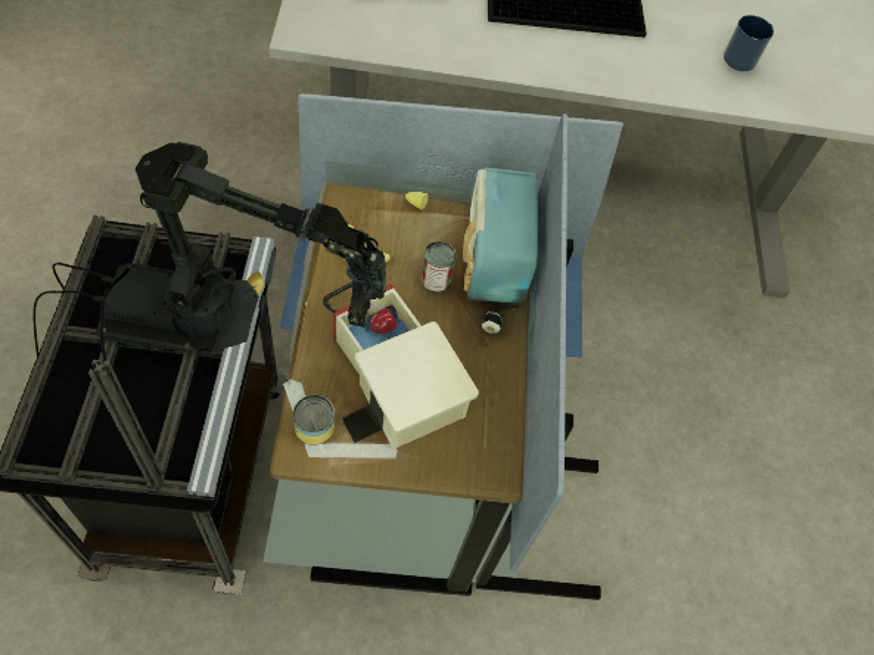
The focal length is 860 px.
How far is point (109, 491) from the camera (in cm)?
135.1
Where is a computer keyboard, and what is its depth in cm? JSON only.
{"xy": [597, 16], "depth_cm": 193.3}
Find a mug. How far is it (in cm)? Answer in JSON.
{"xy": [752, 46], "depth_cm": 186.5}
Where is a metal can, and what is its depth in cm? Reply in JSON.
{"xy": [314, 415], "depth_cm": 136.8}
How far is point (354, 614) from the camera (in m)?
1.90
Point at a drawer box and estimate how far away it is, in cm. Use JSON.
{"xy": [403, 382], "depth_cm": 136.1}
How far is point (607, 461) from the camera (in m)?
2.17
